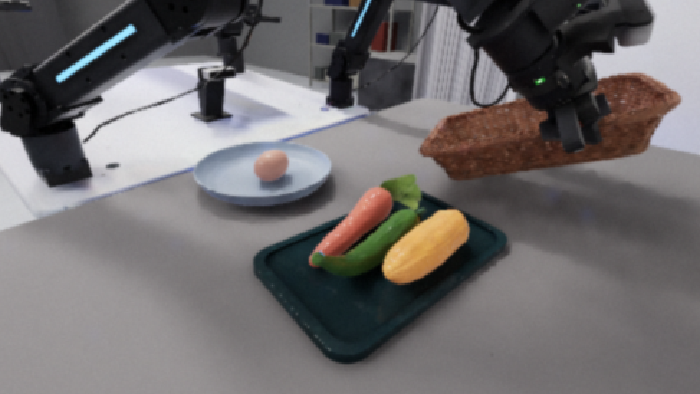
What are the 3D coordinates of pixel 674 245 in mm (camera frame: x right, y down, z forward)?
(414, 61, 427)

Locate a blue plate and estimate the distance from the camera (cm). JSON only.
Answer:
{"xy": [217, 176], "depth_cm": 53.3}

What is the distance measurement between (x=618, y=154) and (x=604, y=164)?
323 mm

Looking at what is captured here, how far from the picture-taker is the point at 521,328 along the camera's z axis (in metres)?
0.306

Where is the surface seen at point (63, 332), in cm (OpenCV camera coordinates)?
(-22.9, 10.9, 29.0)

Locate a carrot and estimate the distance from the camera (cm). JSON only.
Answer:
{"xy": [374, 212], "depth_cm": 40.3}

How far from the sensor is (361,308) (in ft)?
1.031

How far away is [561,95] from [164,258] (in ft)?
1.409

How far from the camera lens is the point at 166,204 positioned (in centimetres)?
46.6

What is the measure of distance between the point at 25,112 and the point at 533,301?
60.5 centimetres

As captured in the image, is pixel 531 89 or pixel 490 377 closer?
pixel 490 377

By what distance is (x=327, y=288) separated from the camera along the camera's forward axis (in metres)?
0.335

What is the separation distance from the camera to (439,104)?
102.6 centimetres

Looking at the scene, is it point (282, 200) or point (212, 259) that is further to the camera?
point (282, 200)

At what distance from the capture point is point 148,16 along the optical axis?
342 millimetres

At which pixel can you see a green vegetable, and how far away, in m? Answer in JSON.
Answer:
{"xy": [354, 258], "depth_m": 0.332}

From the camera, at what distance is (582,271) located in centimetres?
37.7

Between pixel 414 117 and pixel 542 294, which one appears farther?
pixel 414 117

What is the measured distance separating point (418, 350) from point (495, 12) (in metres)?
0.300

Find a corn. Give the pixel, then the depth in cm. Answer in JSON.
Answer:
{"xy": [427, 237], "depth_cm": 33.4}

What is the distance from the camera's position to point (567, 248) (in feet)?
1.356

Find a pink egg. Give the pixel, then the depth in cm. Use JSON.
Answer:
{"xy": [269, 167], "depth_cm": 49.9}
